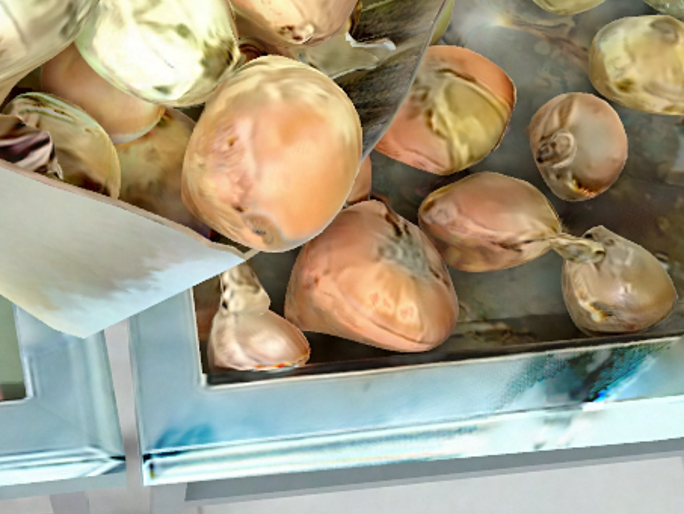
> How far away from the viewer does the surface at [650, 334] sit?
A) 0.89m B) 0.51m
A
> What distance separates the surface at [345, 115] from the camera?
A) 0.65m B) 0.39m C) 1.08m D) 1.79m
A
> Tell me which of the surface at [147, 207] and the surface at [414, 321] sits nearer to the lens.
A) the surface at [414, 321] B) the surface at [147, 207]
B
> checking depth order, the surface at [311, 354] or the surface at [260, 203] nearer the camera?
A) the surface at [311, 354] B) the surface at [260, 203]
B
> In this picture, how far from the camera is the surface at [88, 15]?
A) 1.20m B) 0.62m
B
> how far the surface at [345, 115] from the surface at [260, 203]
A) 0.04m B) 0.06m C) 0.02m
B
